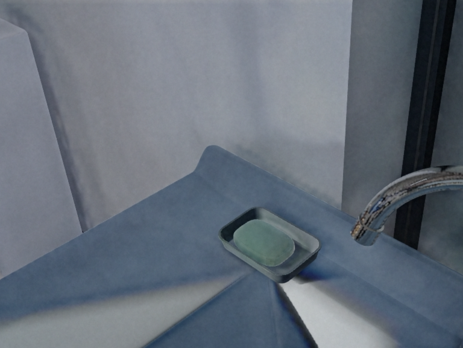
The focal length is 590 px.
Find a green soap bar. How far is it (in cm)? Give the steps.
Pixel: (272, 249)
Edge pixels: (240, 226), (288, 258)
Size in the image = sqrt((288 - 240)^2 + (258 - 226)^2) = 58 px
True size ≈ 8.2 cm
Distance from the camera = focal length * true size / size in the image = 590 * 8.2 / 58 = 83.4 cm
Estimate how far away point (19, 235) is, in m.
1.673
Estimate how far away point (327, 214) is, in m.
0.800
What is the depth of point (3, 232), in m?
1.633
